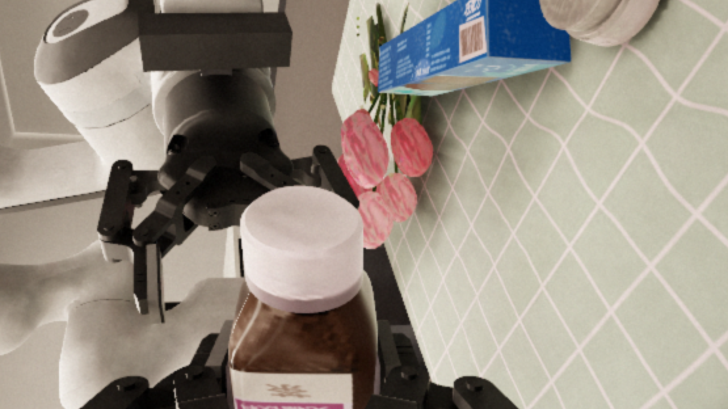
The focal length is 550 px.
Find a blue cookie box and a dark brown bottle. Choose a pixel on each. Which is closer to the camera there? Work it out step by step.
Blue cookie box: pixel (467, 55), depth ≈ 36.9 cm
Dark brown bottle: pixel (293, 275), depth ≈ 15.1 cm
Comparison: 15.1 < 36.9
Closer to the camera: dark brown bottle
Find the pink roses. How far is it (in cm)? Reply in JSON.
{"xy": [407, 142], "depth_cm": 52.4}
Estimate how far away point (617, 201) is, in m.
0.315
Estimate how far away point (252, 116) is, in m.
0.346
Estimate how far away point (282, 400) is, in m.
0.169
